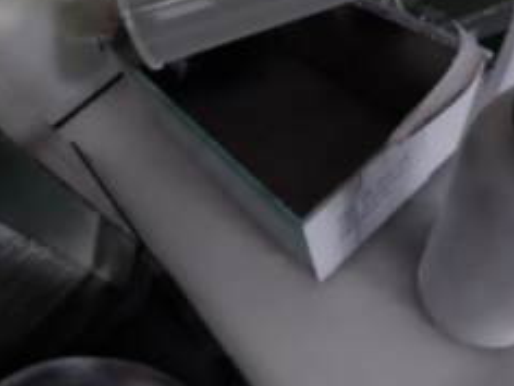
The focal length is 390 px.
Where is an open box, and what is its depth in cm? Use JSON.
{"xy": [347, 110], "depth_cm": 44.1}
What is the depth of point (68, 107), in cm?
56.2
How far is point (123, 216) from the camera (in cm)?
38.3
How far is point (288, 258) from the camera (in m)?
0.371
